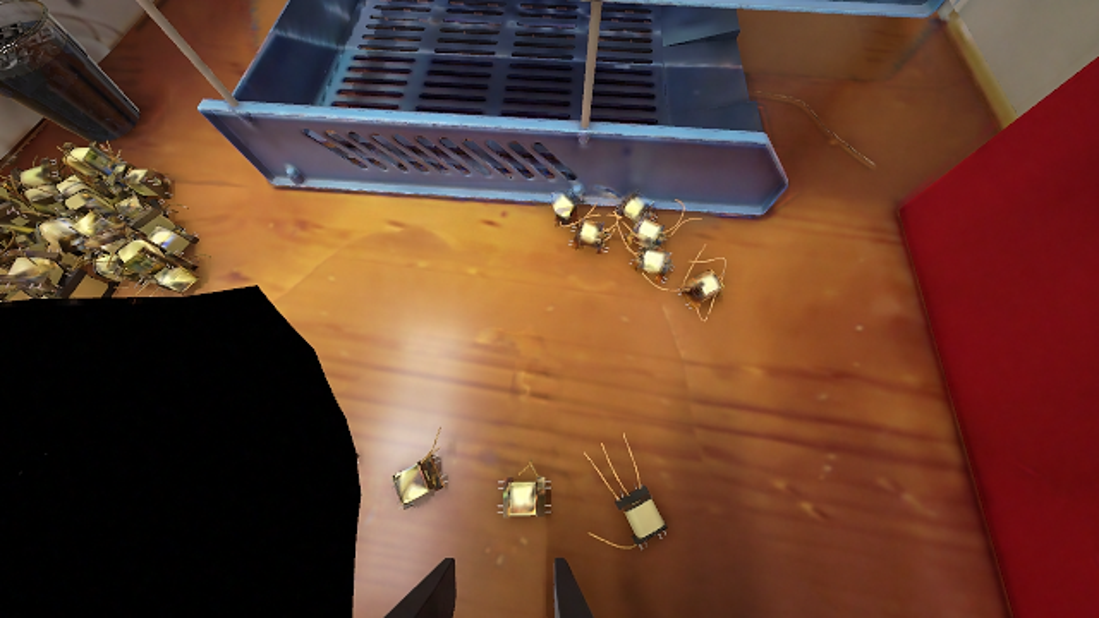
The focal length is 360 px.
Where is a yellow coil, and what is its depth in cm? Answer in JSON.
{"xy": [692, 292], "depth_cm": 21.2}
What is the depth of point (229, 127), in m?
0.21
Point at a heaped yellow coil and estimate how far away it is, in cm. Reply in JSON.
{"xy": [131, 253], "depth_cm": 19.4}
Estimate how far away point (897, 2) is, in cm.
13.4
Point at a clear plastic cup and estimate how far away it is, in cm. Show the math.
Pixel: (67, 100)
Endpoints: (22, 104), (84, 48)
Apparent size = sqrt((84 - 22)**2 + (104 - 48)**2) = 84 px
True size ~ 5.0 cm
Depth = focal length * true size / apparent size = 360 * 5.0 / 84 = 21.4 cm
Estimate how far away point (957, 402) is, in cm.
19.0
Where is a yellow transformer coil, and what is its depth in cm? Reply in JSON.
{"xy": [641, 512], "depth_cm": 16.1}
